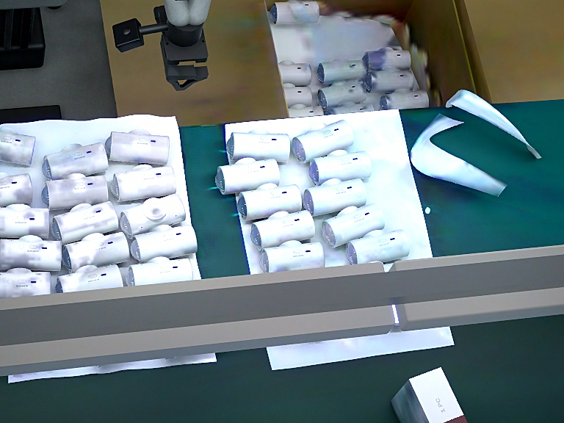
Query: Who is nearer to the camera, the point at (x=484, y=7) or the white cylindrical fitting at pixel (x=258, y=201)?
Result: white cylindrical fitting at pixel (x=258, y=201)
Query: what is distance of the point at (x=427, y=181) to the camera
[meters] Round it. Number only.
Result: 2.7
Query: Where along the depth axis is the point at (x=182, y=130), counting from the camera? [meters] Round it. Number only.
Result: 2.6
Query: i need the depth for the point at (x=9, y=37)
[meters] Round it. Number only.
Result: 3.1
Query: Straight-line distance, the point at (x=427, y=181) to the white cylindrical fitting at pixel (x=258, y=201)? [meters] Round it. Number only.
Result: 0.3
Query: Under 2 m from the camera, the point at (x=232, y=327)?
Result: Yes.
